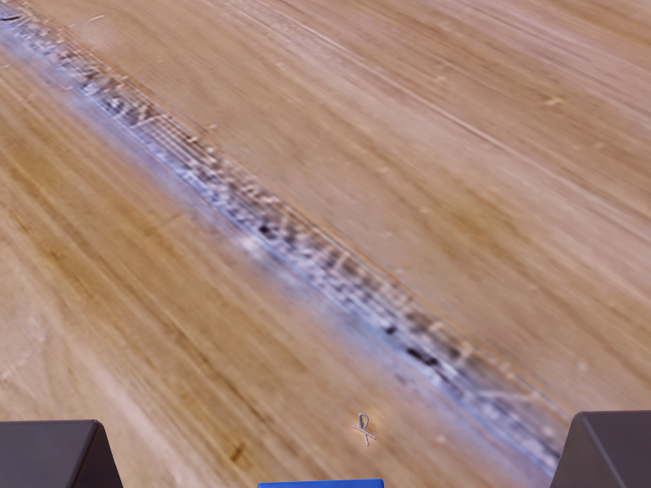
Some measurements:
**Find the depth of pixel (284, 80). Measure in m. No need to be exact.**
~0.36 meters

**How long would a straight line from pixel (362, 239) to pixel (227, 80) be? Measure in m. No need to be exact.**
~0.12 meters

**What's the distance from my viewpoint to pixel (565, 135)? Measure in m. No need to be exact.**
~0.32 meters

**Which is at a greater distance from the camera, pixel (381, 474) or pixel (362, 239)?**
Pixel (362, 239)

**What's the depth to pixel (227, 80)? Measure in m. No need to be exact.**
~0.36 meters

